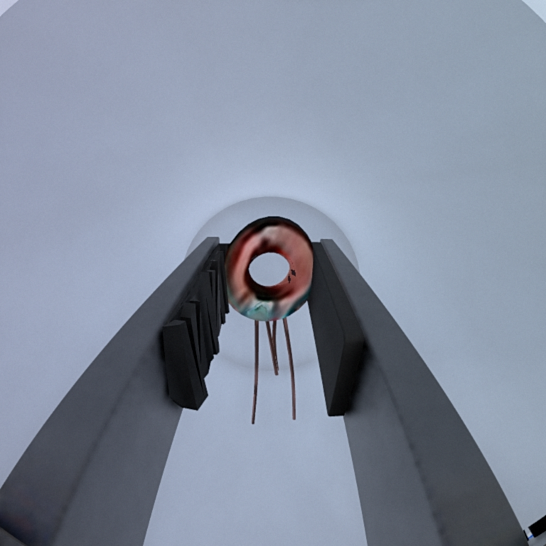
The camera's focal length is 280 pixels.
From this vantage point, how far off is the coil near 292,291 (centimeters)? Approximately 7.9 cm
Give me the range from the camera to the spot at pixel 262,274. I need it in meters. Approximately 0.144 m
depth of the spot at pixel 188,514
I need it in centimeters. Approximately 6.4 cm
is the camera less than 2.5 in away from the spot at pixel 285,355 No
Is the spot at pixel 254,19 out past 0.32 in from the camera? Yes
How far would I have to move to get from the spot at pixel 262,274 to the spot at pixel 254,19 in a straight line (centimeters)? Approximately 12.7 cm
